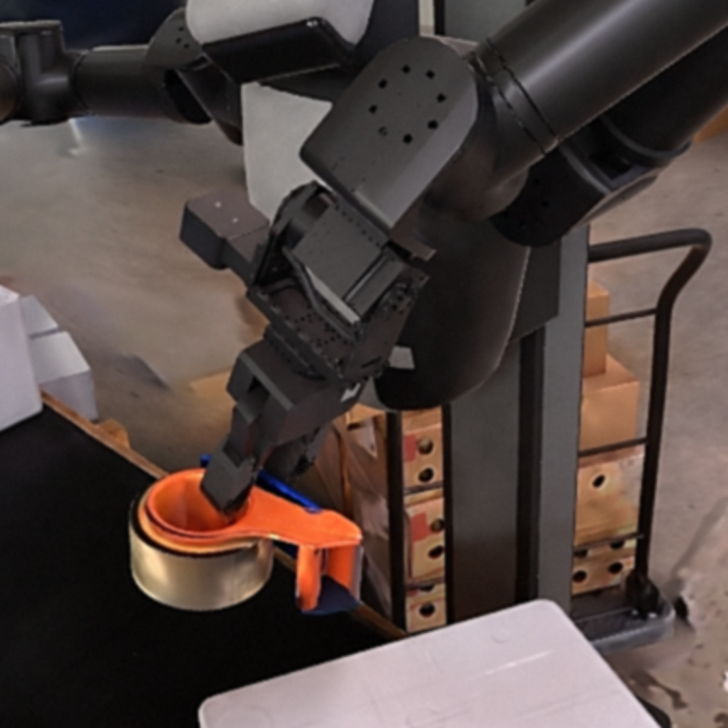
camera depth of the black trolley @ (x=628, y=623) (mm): 2054
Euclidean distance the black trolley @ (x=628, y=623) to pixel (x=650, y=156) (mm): 1405
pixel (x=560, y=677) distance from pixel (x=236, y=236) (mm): 381
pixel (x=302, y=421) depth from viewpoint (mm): 736
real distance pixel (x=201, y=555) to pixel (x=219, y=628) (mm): 403
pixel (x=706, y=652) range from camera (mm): 2227
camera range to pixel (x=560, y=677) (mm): 787
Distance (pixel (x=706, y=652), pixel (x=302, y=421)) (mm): 1736
